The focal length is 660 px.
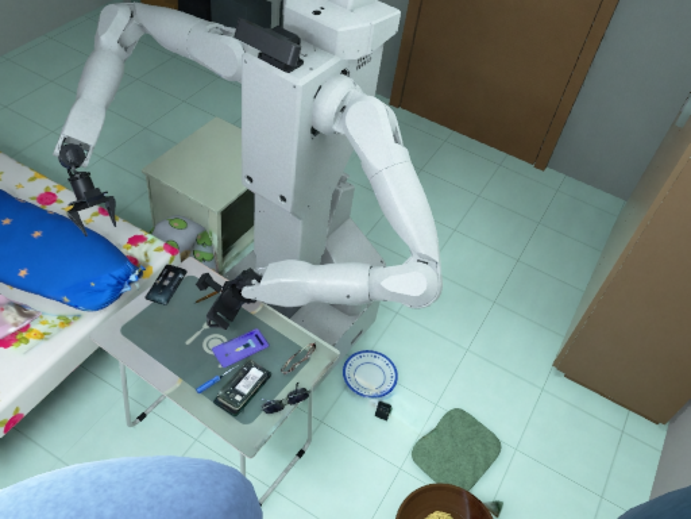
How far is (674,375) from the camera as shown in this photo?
7.557ft

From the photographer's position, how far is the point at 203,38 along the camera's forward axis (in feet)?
5.85

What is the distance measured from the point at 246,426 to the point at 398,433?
31.93 inches

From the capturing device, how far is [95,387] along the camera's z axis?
92.79 inches

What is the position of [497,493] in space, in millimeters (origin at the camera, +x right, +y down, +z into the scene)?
(517, 797, 2261)

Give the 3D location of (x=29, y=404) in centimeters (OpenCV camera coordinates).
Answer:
(-92.9, 42.6, 194.9)

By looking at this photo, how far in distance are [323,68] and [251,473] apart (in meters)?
1.34

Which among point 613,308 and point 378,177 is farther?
point 613,308

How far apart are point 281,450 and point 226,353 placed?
1.906 feet

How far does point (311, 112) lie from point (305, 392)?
0.73 meters

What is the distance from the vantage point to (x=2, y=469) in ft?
6.97

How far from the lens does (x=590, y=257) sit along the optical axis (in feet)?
10.14

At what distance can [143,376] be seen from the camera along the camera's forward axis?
178.6cm

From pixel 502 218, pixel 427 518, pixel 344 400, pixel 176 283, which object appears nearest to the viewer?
pixel 176 283

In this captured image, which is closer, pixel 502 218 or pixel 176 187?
pixel 176 187

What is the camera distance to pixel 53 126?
3278mm

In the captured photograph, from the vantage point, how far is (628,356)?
2357 mm
